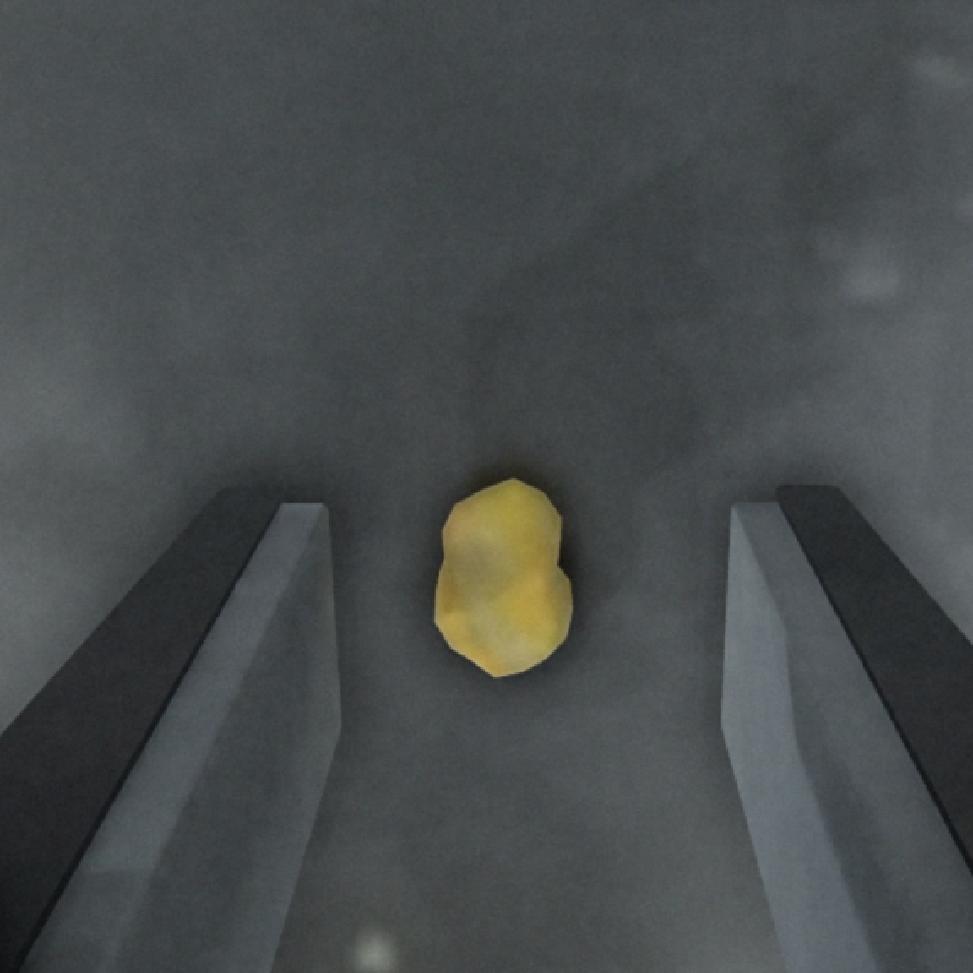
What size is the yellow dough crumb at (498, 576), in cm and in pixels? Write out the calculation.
True size ≈ 1.5 cm
Edge pixels: (485, 488), (513, 673)
Size in pixels = √((513 − 485)² + (673 − 488)²) = 187 px
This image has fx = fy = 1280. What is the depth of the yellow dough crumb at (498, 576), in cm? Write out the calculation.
Depth = focal length × true size / size in pixels = 1280 × 1.5 / 187 = 10.3 cm
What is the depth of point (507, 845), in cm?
11.1
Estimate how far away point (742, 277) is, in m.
0.096
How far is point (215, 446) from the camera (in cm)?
9.9
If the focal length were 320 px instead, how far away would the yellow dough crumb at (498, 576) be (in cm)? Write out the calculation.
Depth = focal length × true size / size in pixels = 320 × 1.5 / 187 = 2.6 cm
